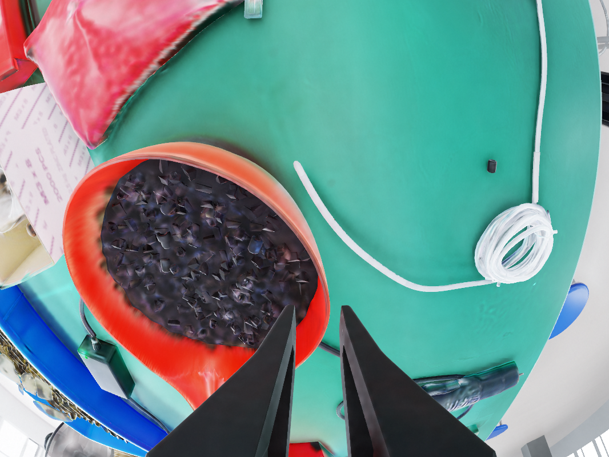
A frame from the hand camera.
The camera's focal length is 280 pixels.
Question: Does reaching the white coiled cable at pixel column 493, row 233 mean moving the hand left or right?
Answer: right

Question: Does reaching the power adapter at pixel column 113, row 368 mean moving the hand left or right?
Answer: left

Question: Does reaching the black electric screwdriver at pixel column 502, row 381 mean moving the hand left or right?
Answer: right

Question: Does reaching the spot at pixel column 128, row 336 mean moving the hand left or right?
Answer: left

Question: Does reaching the spot at pixel column 235, row 200 mean moving the hand left or right?
Answer: left

Question: Estimate the distance from the camera to the white coiled cable at pixel column 493, row 233. Use centimeters.
Answer: 19.6

